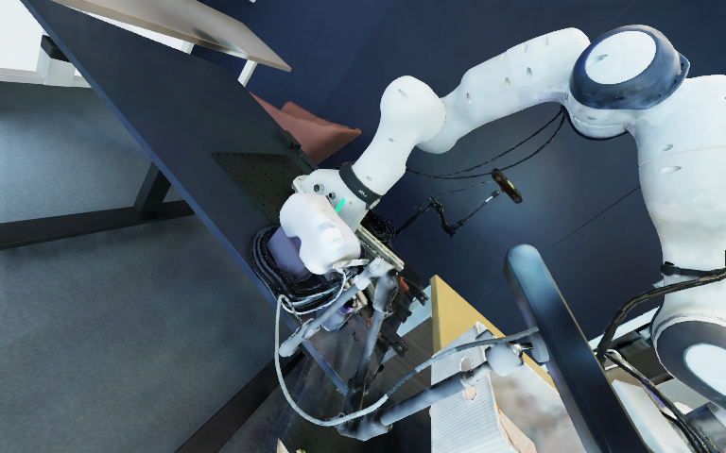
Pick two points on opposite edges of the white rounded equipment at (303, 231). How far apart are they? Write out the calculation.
True size ≈ 16.9 cm
Edge pixels: (284, 204), (332, 271)
Size in the image = √((332 - 284)² + (271 - 204)²) = 82 px
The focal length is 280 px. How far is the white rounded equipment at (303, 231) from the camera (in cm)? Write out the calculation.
Distance from the camera = focal length · true size / size in the image = 280 · 16.9 / 82 = 57.7 cm
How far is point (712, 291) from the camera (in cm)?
41.2
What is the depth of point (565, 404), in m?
0.222
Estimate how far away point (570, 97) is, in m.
0.442
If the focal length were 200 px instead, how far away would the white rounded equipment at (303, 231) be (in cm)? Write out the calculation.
Distance from the camera = focal length · true size / size in the image = 200 · 16.9 / 82 = 41.2 cm
